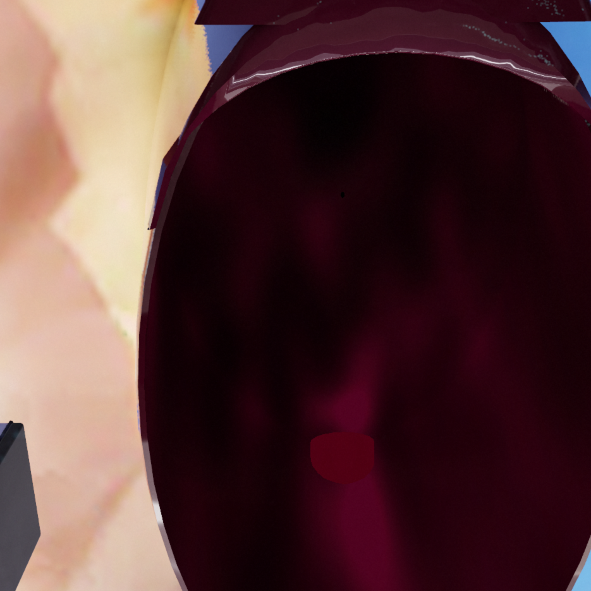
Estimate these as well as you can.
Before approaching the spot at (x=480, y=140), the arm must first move 4 cm to the right and 2 cm up.
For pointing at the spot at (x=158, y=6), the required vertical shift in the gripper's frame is up.
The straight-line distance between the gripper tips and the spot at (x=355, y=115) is 12 cm.
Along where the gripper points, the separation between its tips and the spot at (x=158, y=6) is 12 cm.
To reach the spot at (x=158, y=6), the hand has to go left.
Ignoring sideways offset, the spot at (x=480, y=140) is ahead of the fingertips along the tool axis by 12 cm.
